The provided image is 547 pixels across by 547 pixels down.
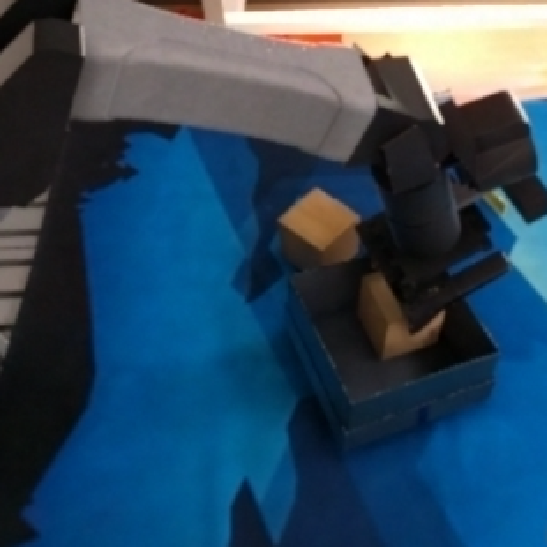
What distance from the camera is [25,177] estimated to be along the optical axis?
484mm

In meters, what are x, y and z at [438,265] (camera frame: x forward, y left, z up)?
(0.661, -0.138, 0.007)

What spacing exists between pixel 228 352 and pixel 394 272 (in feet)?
0.677

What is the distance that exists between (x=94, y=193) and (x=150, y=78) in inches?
19.27

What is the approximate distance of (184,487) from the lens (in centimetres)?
72.7

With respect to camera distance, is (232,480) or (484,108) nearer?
(484,108)

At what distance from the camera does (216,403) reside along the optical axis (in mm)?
772

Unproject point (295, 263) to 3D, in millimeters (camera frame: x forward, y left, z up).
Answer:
(854, -25, 11)

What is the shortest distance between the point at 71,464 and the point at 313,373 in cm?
22.1

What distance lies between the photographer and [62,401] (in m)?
0.767

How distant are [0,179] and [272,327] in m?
0.383

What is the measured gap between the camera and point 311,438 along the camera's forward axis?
2.437ft

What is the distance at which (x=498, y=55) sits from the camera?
7.142 ft

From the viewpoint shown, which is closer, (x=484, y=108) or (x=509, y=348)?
(x=484, y=108)

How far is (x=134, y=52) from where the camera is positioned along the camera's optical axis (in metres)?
0.451

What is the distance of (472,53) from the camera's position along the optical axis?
2.186 metres
